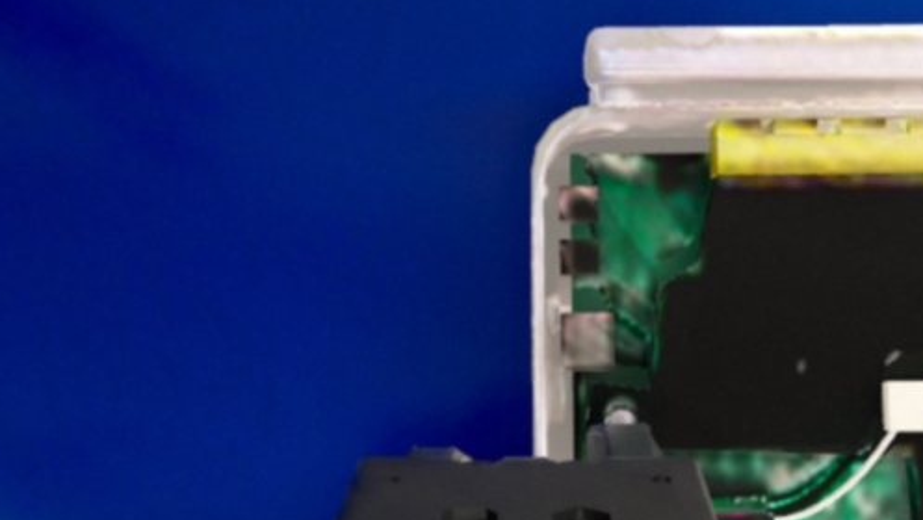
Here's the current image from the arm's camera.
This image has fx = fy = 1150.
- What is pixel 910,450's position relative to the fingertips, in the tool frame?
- 7.7 centimetres to the right / 1.5 centimetres down / 3.4 centimetres forward.
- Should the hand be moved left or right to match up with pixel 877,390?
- Right.
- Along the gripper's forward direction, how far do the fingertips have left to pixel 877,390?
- Approximately 3.8 centimetres.
